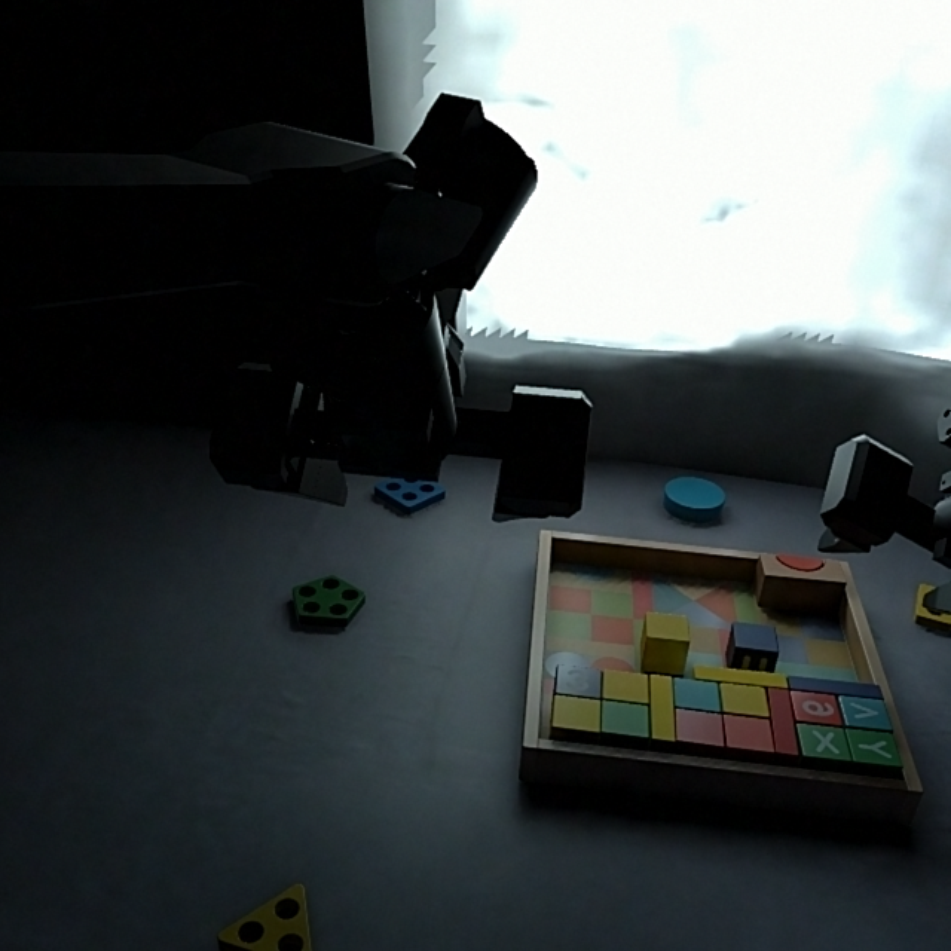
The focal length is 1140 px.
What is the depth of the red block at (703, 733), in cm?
67.5
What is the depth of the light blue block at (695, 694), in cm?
70.3
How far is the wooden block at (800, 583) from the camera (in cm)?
81.8
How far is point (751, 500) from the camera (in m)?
0.988
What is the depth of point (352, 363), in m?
0.442
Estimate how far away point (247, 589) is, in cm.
83.3
